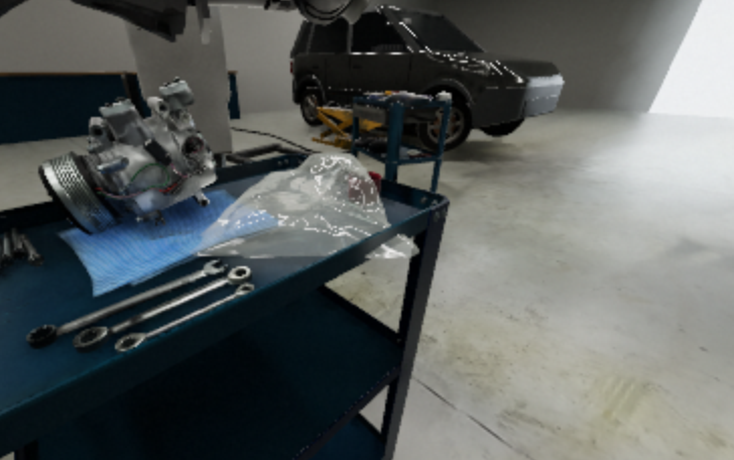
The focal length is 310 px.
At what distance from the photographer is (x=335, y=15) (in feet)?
1.12

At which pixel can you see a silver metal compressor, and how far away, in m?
(168, 142), 0.368 m

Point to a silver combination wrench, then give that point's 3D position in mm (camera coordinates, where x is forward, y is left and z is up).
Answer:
[148, 295], at (275, 220, -66)

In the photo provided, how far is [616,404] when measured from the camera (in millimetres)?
1156

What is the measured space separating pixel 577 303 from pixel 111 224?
1.85m

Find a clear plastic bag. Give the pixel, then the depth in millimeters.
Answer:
(297, 202), 470 millimeters

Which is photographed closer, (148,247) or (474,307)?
(148,247)

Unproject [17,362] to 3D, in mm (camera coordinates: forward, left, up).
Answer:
(198, 277, -105)

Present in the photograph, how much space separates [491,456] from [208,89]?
48.26 inches

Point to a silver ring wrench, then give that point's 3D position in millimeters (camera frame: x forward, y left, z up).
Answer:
(81, 339), at (218, 238, -92)

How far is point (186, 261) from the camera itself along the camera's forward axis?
1.106 feet

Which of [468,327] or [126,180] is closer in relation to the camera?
[126,180]

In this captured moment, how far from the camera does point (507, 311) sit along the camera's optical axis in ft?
5.05

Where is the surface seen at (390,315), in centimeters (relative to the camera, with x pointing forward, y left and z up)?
(142.9, -7.8, -39.8)

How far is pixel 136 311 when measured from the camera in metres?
0.26

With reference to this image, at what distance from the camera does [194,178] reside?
40.2cm

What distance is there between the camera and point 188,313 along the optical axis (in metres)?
0.27

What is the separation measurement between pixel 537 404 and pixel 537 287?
2.424 ft

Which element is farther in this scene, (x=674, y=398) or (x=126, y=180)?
(x=674, y=398)

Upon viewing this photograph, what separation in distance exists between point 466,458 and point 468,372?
32.0cm

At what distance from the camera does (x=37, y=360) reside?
20.2 centimetres
